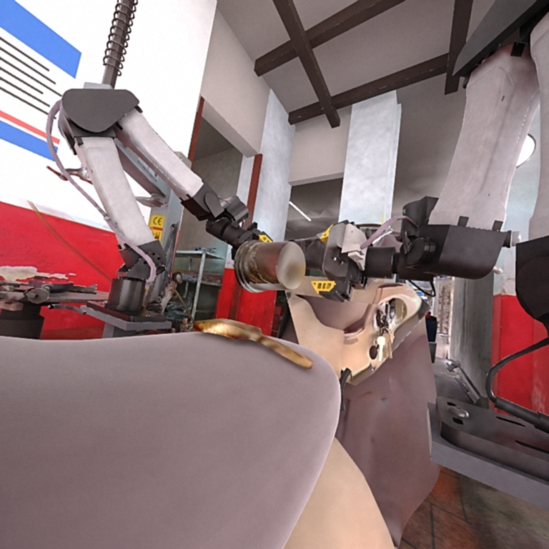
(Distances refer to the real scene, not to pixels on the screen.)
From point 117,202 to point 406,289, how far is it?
2.222ft

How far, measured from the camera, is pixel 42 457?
0.250 ft

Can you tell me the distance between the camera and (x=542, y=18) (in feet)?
0.629

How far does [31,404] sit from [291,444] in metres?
0.135

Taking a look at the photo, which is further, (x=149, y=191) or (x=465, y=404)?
(x=149, y=191)

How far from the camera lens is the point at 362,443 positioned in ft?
1.859

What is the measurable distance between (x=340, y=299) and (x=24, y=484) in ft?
1.352

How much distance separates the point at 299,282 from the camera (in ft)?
1.616

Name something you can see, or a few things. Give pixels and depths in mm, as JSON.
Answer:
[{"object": "bucket", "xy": [277, 269], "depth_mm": 436}, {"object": "brush", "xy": [246, 330], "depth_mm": 287}]

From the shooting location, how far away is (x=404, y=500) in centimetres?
51.0

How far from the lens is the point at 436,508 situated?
1.035m

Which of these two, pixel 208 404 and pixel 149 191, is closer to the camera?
pixel 208 404

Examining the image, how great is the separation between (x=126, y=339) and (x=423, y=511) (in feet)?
4.916

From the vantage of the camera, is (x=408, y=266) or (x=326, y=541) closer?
(x=326, y=541)

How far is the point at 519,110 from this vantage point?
236mm

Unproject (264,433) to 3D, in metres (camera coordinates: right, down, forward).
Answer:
(-0.006, 0.098, 0.139)

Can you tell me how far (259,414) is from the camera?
15.1 centimetres

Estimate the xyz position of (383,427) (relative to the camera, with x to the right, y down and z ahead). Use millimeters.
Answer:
(270, 380, 559)
